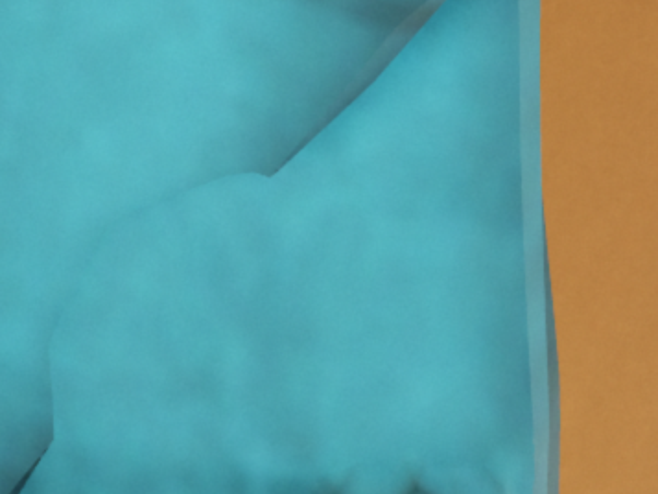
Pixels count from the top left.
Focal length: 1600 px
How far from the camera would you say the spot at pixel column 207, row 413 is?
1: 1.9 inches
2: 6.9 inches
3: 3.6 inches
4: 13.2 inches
3
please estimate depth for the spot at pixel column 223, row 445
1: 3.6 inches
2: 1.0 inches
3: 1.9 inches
1
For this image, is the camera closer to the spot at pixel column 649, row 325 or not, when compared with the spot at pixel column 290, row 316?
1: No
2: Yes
1
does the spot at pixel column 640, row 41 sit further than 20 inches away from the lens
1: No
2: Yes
1
